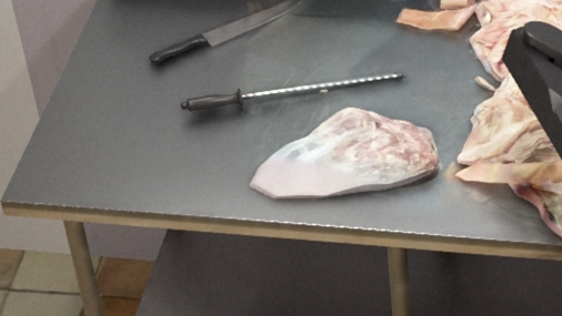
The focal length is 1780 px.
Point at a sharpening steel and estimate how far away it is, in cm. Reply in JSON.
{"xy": [219, 99], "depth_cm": 351.8}
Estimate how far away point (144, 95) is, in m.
3.58
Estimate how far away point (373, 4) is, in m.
3.79
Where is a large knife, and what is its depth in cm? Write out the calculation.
Pixel: (223, 34)
Opposite edges: (148, 60), (293, 8)
Size in pixels = √((293 − 148)² + (60 − 8)²) = 154 px
True size ≈ 33.5 cm
Depth = focal length × true size ÷ size in pixels = 1780 × 33.5 ÷ 154 = 387.2 cm
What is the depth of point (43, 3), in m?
4.01
